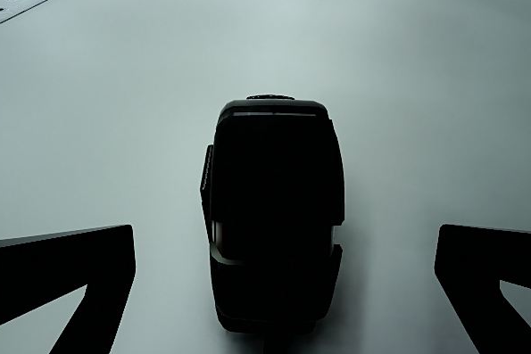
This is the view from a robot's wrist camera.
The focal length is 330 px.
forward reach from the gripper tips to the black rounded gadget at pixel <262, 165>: 1.3 centimetres.
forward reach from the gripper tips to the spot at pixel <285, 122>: 2.5 centimetres.
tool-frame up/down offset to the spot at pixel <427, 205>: 2.7 centimetres down.
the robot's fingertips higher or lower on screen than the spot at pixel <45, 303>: Higher.
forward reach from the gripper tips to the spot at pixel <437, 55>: 23.9 centimetres.
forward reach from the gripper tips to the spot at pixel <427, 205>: 9.5 centimetres.
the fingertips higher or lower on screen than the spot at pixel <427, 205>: Lower.
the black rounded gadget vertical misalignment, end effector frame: 1.9 centimetres up.
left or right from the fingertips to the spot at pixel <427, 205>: Right.
